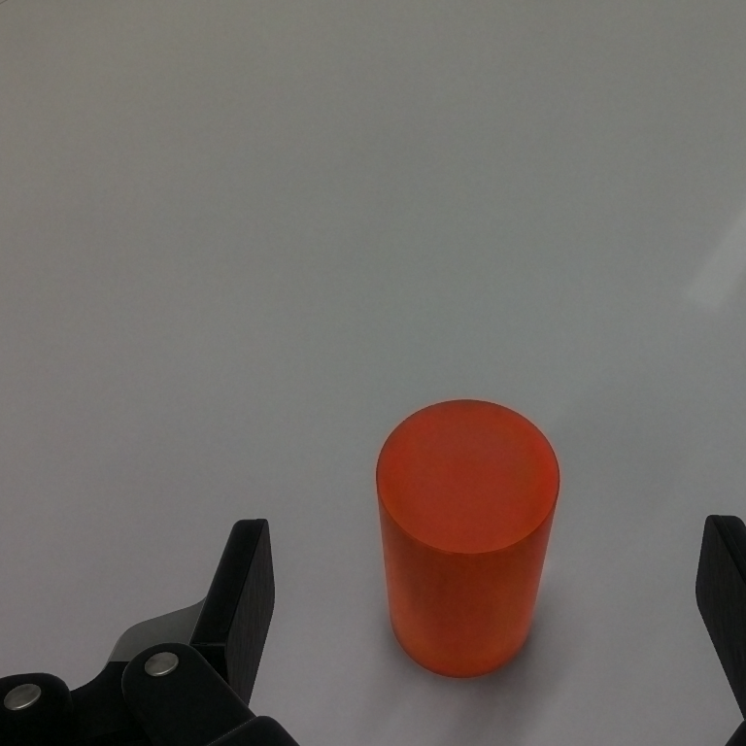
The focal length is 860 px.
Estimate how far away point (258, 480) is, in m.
0.304
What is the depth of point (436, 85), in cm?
45.9
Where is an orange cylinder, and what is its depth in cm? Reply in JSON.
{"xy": [475, 563], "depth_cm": 20.1}
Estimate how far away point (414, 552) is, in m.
0.205
